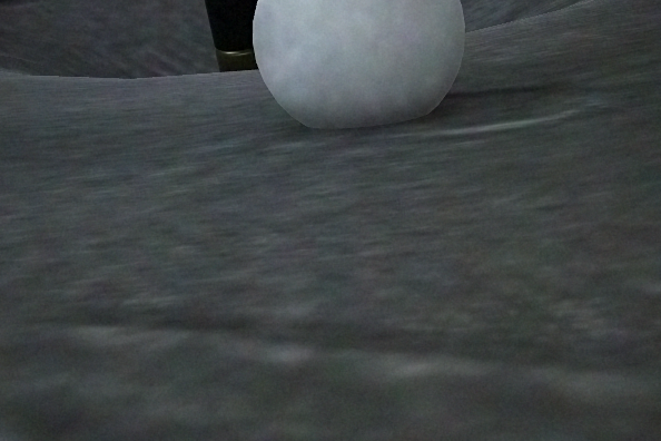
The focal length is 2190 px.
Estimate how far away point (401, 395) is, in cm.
25.8
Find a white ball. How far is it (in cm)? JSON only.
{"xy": [370, 10], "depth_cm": 42.7}
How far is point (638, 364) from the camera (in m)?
0.26
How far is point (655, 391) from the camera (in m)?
0.25
